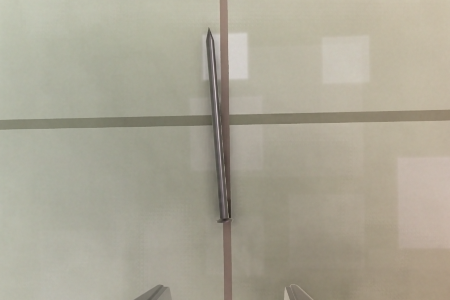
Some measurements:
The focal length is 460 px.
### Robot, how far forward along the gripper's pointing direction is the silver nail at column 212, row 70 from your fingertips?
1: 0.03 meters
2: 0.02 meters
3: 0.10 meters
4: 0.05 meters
3: 0.10 meters

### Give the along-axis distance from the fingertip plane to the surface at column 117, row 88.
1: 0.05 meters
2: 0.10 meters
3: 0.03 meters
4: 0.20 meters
2: 0.10 meters

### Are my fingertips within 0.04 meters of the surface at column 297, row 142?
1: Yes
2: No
2: No

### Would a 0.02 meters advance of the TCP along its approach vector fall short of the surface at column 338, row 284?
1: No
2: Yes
2: Yes

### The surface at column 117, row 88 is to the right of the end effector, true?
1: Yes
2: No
2: No

